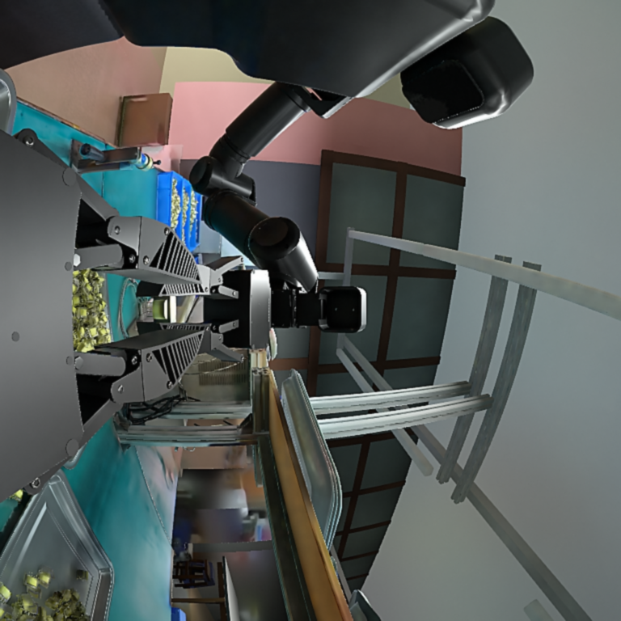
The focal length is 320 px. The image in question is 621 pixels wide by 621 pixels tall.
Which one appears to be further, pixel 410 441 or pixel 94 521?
pixel 410 441

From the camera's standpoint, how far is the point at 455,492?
927mm

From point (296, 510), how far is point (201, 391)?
49.9 cm

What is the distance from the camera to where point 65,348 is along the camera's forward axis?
6.4cm

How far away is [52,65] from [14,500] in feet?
5.80

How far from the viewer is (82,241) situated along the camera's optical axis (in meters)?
0.10

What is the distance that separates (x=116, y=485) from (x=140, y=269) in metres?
0.64

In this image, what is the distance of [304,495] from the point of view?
1.095ft

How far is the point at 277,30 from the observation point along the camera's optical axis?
0.791 ft

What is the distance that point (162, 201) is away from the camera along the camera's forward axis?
0.95 metres

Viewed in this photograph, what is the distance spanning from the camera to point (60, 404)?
61 mm

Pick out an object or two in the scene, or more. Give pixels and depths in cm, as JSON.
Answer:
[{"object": "transformer", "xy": [167, 305], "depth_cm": 19.1}]

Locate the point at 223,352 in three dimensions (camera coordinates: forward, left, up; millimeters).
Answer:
(271, 76, -36)

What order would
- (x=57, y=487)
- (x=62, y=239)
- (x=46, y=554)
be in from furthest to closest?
(x=57, y=487) > (x=46, y=554) > (x=62, y=239)

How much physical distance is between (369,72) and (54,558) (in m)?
0.75

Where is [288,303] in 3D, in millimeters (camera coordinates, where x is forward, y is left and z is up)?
(350, 24, 8)

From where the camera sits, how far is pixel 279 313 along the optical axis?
0.35 m

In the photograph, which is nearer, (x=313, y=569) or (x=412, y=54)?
(x=412, y=54)
